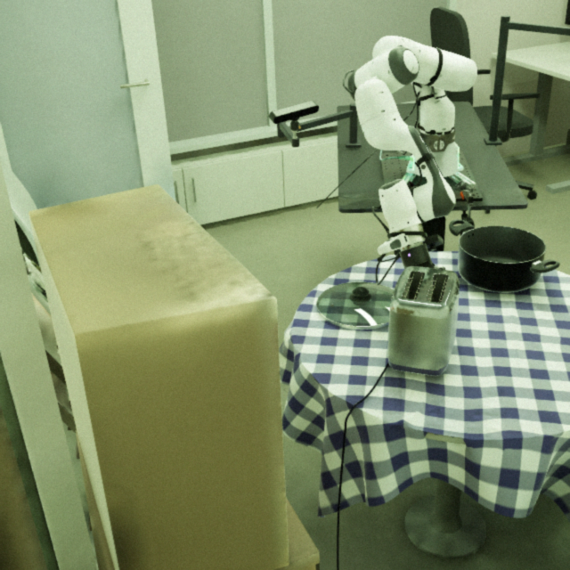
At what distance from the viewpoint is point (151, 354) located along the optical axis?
1043 millimetres

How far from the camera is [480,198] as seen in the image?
240.9cm

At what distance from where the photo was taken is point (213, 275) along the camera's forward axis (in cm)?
112.6

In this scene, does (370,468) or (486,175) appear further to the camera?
(486,175)

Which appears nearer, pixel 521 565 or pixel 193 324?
pixel 193 324

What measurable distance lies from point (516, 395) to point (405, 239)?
489 millimetres

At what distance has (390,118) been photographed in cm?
202.2

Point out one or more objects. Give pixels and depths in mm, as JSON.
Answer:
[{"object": "glass pot lid", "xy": [358, 306], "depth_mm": 2043}, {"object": "black cooking pot", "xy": [491, 256], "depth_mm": 2314}, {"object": "silver toaster", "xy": [419, 301], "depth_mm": 1752}]

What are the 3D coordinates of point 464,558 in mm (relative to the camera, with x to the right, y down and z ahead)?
(538, 821, 2245)

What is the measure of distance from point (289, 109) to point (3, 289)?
1.188 m

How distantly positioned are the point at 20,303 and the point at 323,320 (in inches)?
31.62

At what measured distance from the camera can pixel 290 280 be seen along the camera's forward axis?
379.2 centimetres

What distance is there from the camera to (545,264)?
205.4 centimetres

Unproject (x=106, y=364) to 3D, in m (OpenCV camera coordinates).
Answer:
(-0.245, 0.109, 1.029)

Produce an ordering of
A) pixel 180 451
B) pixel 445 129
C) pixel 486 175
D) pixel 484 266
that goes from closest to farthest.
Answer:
1. pixel 180 451
2. pixel 484 266
3. pixel 445 129
4. pixel 486 175

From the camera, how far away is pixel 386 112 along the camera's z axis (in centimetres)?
202.1

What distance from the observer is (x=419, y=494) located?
247.9cm

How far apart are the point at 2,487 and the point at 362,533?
4.636 feet
